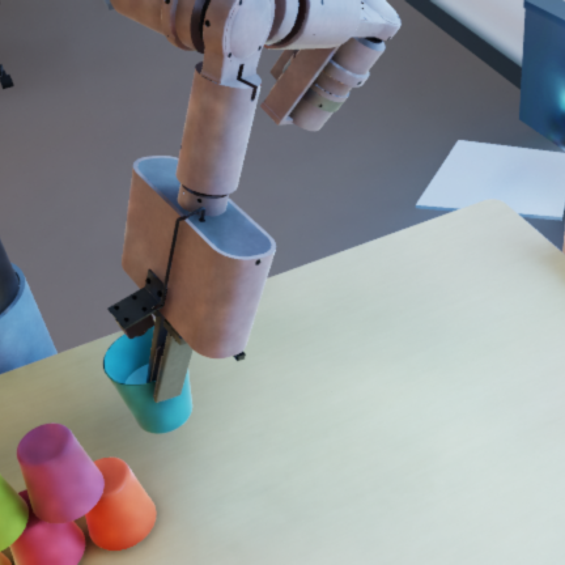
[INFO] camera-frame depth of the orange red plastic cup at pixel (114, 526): 866 mm.
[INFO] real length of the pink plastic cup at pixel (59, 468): 100 mm.
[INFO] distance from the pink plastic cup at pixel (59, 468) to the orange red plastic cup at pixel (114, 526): 114 mm.
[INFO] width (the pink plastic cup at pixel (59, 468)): 68 mm.
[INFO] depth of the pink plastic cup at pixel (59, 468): 790 mm.
